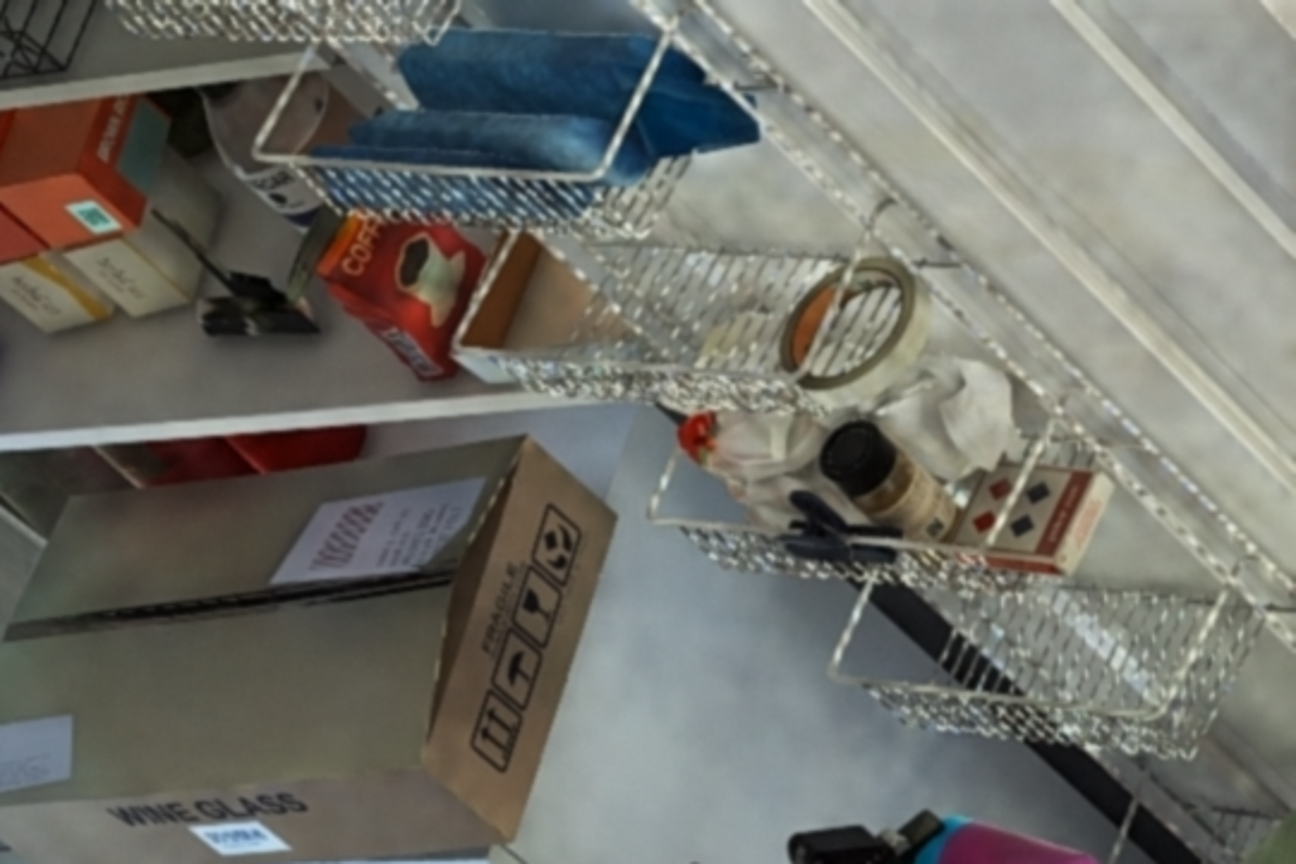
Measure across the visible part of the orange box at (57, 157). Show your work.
Real size: about 10.7 cm
Edges: (4, 141), (150, 186)
Apparent size = sqrt((150 - 4)^2 + (186 - 141)^2) = 153 px
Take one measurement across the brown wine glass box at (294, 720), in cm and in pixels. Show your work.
Real size: about 30.7 cm
Edges: (268, 471), (309, 863)
Apparent size = sqrt((309 - 268)^2 + (863 - 471)^2) = 394 px
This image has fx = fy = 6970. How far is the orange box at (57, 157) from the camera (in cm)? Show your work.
Distance from the camera = focal length * real size / apparent size = 6970 * 10.7 / 153 = 487.4 cm
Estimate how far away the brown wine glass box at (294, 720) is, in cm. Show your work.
Distance from the camera = focal length * real size / apparent size = 6970 * 30.7 / 394 = 543.1 cm
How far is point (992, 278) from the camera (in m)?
4.021
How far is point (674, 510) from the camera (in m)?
5.235
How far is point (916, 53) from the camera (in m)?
3.809
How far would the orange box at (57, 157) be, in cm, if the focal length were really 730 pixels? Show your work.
Distance from the camera = focal length * real size / apparent size = 730 * 10.7 / 153 = 51.1 cm
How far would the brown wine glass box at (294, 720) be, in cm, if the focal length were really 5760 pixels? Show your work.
Distance from the camera = focal length * real size / apparent size = 5760 * 30.7 / 394 = 448.8 cm
